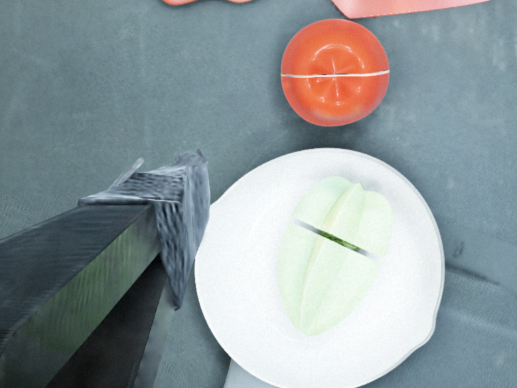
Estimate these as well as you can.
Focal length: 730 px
The estimated width of the green toy fruit located at (331, 290) is 4.3 centimetres.
A ruler laid along the red toy fruit located at (340, 37) would read about 4.6 centimetres.
A string stretched from the green toy star fruit located at (369, 217) to the red toy fruit located at (340, 37) would measure 8.8 centimetres.
